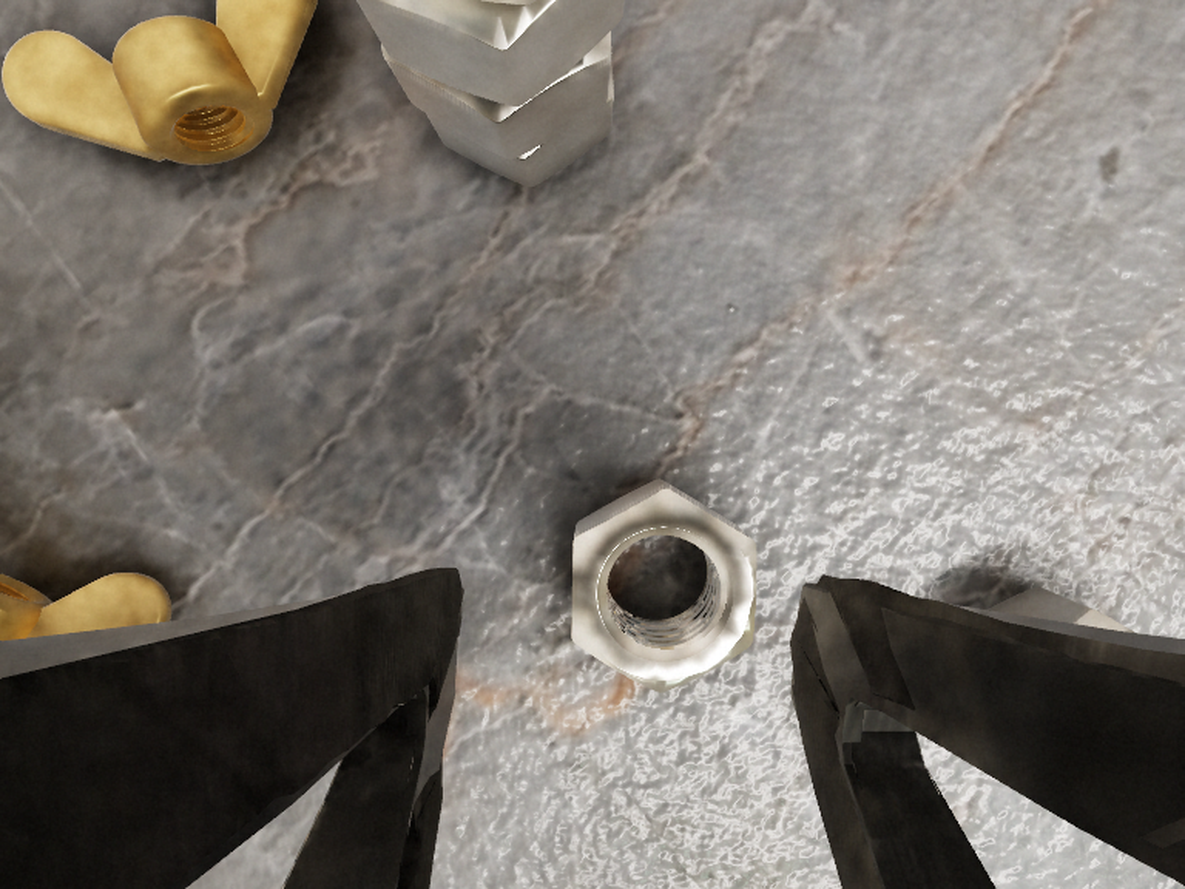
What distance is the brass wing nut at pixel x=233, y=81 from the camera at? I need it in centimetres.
7.9 centimetres.
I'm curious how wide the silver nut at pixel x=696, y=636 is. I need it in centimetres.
2.3 centimetres.
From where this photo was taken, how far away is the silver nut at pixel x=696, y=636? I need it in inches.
3.3 inches.
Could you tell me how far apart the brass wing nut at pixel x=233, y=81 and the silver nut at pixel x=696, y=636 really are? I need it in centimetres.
9.0 centimetres.
